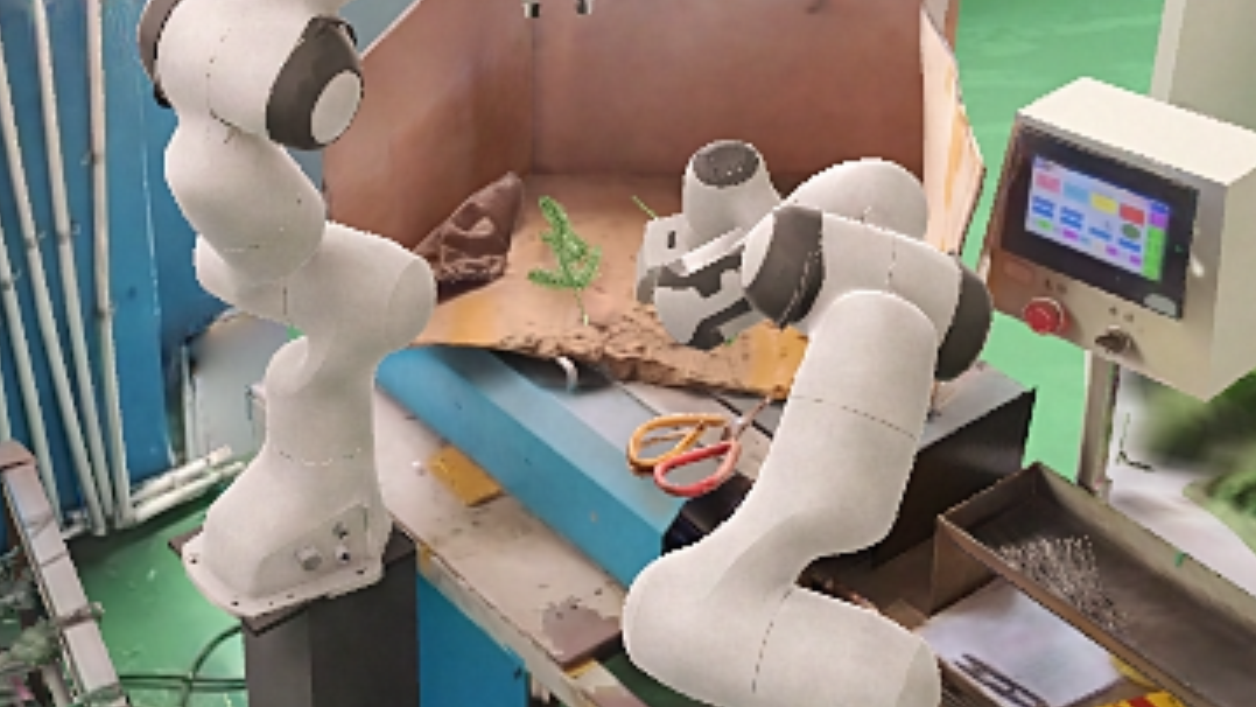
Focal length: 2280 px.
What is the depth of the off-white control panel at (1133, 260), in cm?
235.0
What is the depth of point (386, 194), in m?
2.589
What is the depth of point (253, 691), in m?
2.552
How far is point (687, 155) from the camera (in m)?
2.880
